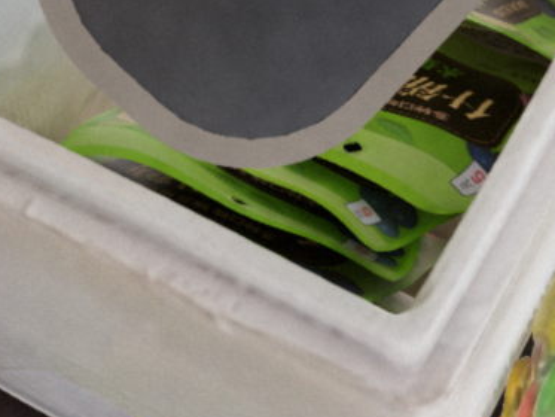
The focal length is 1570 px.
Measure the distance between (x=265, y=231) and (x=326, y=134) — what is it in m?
0.331

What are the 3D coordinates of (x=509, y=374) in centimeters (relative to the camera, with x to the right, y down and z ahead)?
(8.5, 6.1, 56.9)

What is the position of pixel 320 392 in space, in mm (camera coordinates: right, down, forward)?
(12, 51, 437)

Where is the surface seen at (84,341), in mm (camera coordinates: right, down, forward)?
(-62, 43, 508)

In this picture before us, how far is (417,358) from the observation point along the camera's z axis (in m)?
0.416

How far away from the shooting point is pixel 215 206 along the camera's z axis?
20.88 inches

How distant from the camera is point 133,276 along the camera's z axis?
44.3 centimetres

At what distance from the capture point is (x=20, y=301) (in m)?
0.506

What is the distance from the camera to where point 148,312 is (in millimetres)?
460

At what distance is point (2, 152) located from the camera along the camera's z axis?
1.472 ft

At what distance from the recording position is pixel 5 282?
498mm

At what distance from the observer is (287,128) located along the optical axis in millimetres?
192

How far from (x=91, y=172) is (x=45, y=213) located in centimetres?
1.8

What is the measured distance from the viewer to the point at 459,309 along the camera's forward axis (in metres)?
0.429
